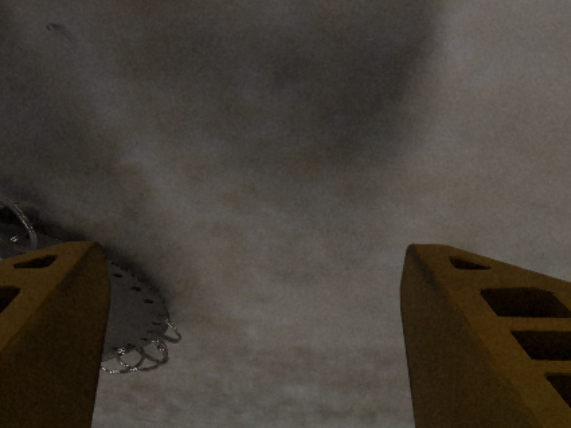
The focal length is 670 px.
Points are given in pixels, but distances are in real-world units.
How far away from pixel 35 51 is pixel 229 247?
0.09m

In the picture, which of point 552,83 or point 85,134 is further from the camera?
point 85,134

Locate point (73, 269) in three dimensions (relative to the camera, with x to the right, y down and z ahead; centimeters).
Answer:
(-3.1, 0.8, 9.9)

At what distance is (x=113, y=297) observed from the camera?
239 millimetres

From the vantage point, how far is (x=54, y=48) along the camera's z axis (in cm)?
13.5

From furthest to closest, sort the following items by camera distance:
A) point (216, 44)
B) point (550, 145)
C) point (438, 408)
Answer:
point (550, 145) > point (216, 44) > point (438, 408)

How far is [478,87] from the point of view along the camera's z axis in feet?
0.45

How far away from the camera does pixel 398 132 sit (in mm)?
151

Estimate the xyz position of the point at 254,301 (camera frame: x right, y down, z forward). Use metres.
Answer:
(-0.011, 0.032, 0.249)

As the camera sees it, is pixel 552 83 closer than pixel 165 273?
Yes

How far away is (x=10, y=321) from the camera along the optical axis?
0.08m

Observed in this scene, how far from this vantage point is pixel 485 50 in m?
0.13

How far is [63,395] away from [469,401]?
0.183 ft

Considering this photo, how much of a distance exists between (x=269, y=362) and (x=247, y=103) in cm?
19.6

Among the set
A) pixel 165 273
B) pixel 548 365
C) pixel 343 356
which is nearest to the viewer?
pixel 548 365

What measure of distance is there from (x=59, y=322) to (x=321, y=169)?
3.47 inches

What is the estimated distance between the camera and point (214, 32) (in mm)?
128

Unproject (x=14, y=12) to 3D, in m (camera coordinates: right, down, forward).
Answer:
(-0.051, -0.038, 0.127)

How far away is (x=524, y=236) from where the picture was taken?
0.622 ft

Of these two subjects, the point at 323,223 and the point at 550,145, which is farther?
the point at 323,223

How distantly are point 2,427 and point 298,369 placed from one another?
10.13 inches

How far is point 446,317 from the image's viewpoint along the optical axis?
0.09m

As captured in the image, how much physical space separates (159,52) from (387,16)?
0.149 feet
